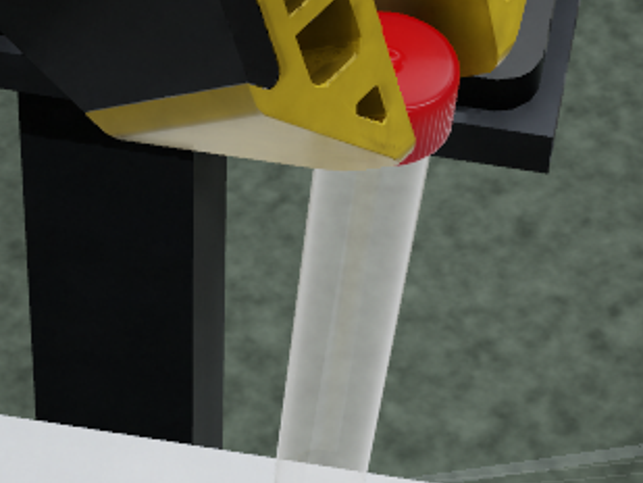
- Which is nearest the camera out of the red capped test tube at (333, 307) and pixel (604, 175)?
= red capped test tube at (333, 307)
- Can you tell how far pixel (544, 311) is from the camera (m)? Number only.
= 1.48
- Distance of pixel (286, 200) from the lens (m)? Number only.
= 1.52
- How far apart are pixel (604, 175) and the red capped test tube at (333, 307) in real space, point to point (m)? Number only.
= 1.06
